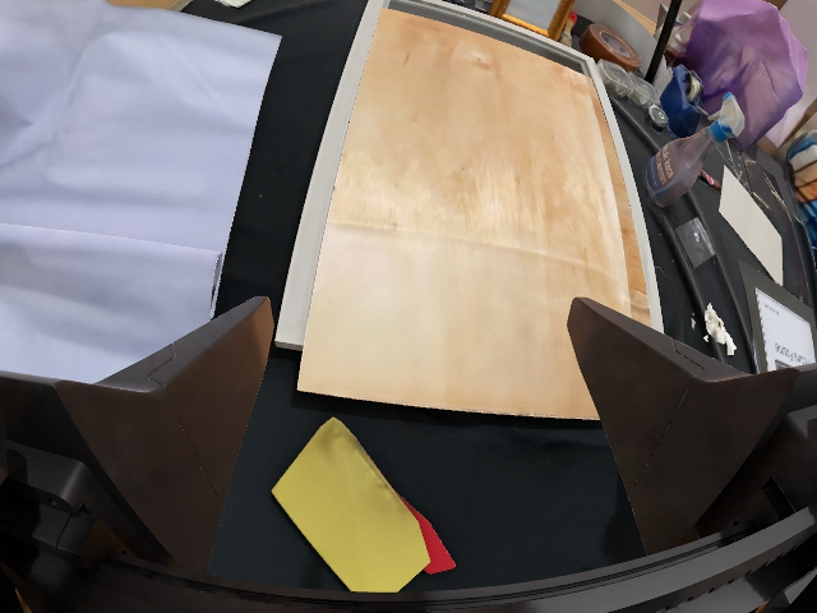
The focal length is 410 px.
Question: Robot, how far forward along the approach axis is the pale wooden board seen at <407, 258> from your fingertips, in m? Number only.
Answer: 0.247

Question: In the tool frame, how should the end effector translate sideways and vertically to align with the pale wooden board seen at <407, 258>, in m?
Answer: 0.002 to the right and 0.088 down

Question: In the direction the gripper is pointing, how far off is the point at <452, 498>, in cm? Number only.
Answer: 10.4

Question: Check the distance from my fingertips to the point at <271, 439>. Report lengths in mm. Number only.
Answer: 253

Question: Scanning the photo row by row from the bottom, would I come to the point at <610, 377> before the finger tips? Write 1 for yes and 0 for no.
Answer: 1

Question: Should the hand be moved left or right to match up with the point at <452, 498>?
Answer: right

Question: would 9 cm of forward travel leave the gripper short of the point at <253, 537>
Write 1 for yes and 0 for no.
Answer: 0

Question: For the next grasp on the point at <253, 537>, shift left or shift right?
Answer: left

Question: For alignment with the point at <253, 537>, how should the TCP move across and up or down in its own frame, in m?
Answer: 0.129 to the left and 0.243 down

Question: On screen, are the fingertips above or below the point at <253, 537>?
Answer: above

